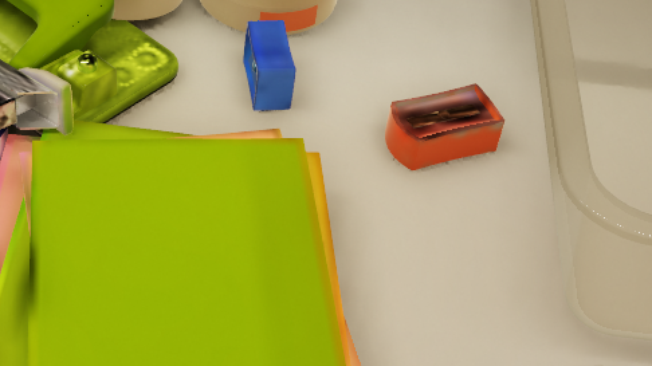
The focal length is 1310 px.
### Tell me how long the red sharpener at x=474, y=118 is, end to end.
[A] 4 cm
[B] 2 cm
A

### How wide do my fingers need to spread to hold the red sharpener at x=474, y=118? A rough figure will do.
2 cm.

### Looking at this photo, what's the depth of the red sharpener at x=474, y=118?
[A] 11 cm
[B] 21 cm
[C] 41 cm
C

